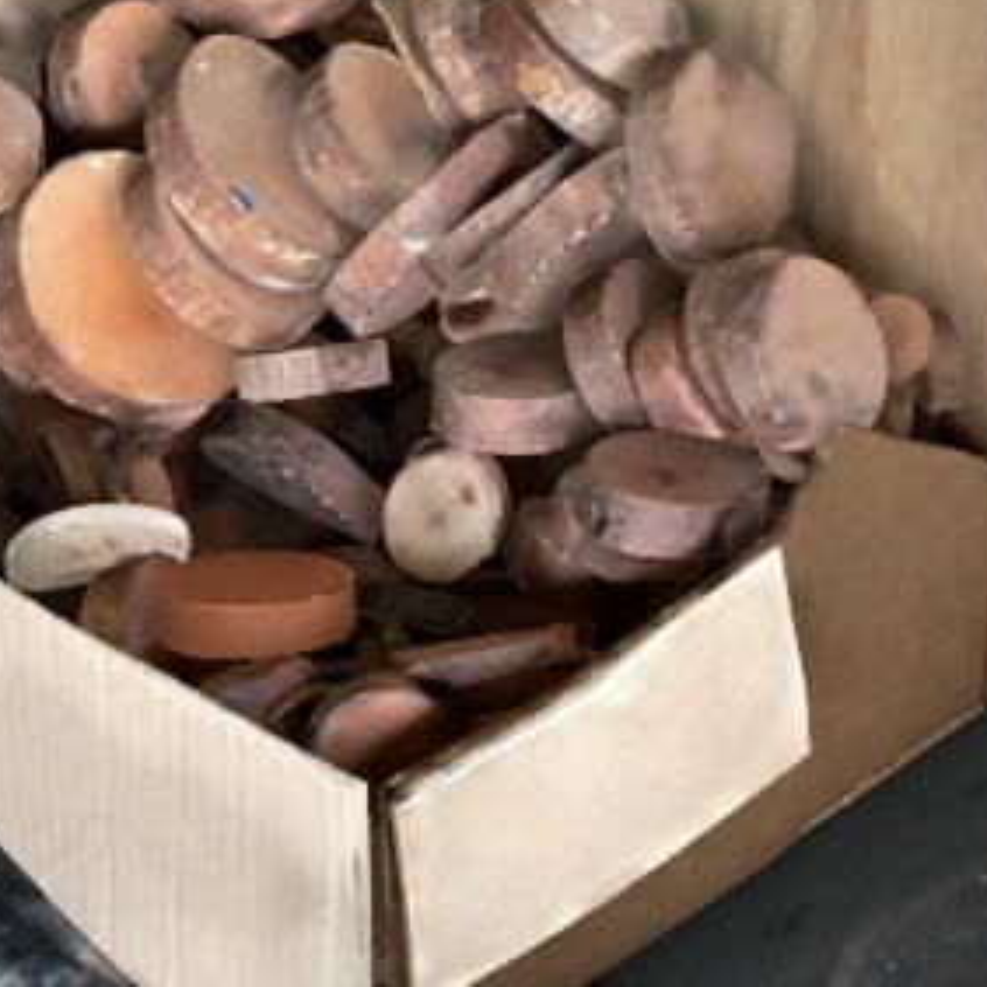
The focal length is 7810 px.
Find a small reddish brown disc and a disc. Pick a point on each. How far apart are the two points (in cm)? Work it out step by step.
Small reddish brown disc: at (288, 593), depth ≈ 237.3 cm
Disc: at (638, 481), depth ≈ 237.0 cm
Gap in the image plane ≈ 11.2 cm
Depth gap = 237.3 − 237.0 = 0.3 cm
Total distance = √(gap in the image plane² + depth gap²) = √(11.2² + 0.3²) = 11.2 cm
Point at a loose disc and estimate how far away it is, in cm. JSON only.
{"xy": [687, 190], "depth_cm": 241.0}
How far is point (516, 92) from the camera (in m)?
2.459
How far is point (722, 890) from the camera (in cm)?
243.9
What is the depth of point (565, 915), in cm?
235.1
